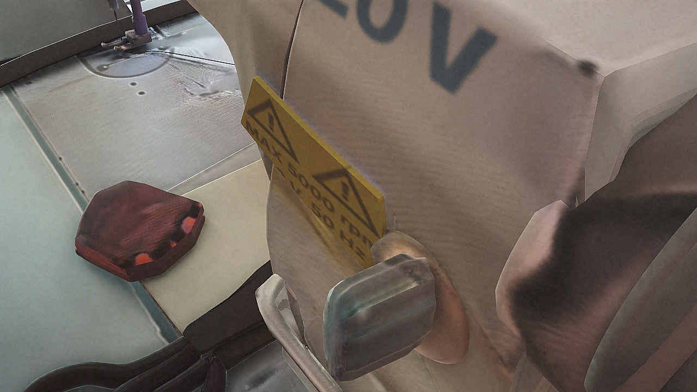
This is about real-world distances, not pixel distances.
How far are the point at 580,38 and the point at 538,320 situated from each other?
0.058m

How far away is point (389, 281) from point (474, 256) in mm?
21

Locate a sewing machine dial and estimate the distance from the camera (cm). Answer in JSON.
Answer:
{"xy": [367, 338], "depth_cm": 15.5}

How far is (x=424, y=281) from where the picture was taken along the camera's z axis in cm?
16.2

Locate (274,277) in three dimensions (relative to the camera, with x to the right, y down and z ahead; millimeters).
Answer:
(-27, 30, 244)

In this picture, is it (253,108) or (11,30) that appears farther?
(11,30)

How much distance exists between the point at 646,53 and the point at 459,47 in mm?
37

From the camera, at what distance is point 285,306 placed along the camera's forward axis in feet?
0.756

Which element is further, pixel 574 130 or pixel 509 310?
pixel 509 310

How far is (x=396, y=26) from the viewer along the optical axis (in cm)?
15.5

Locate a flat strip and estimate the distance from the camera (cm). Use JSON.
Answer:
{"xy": [101, 36], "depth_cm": 49.9}

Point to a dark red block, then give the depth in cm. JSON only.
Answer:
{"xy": [117, 223], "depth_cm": 34.8}

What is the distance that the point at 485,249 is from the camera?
0.151 m

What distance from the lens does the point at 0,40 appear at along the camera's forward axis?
0.500 m

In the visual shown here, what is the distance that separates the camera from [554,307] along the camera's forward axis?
0.136m

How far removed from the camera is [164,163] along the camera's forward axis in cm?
41.2

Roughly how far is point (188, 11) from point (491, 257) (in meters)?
0.445

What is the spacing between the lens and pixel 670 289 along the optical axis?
0.116 metres

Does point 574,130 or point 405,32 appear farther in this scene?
point 405,32

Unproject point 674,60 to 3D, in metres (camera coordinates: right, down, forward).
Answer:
(0.059, -0.025, 0.121)
